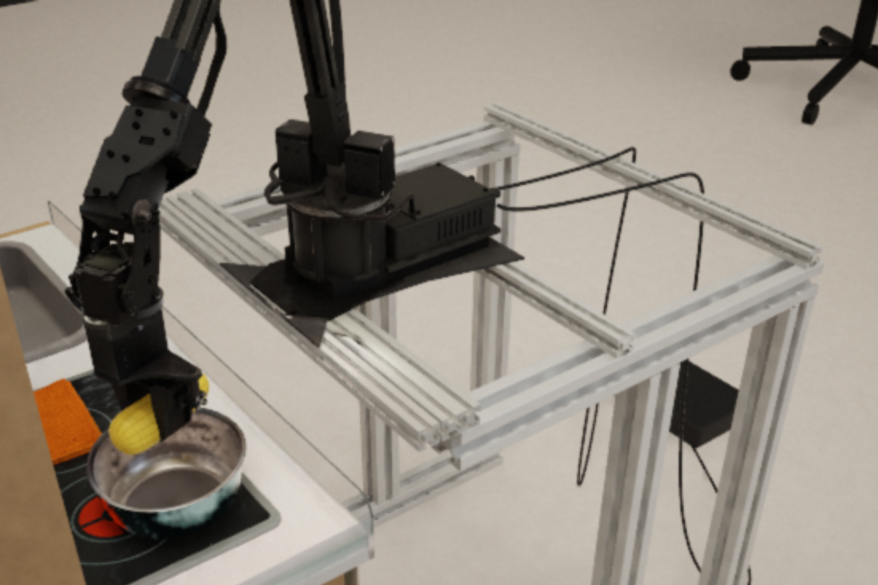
### The yellow corn at (x=131, y=440) is how far from the camera? No need to be exact.
73 cm from the camera.

### will need to grip the yellow corn at (x=131, y=440), how wide is it
No need to be exact.
The yellow corn at (x=131, y=440): about 3 cm.

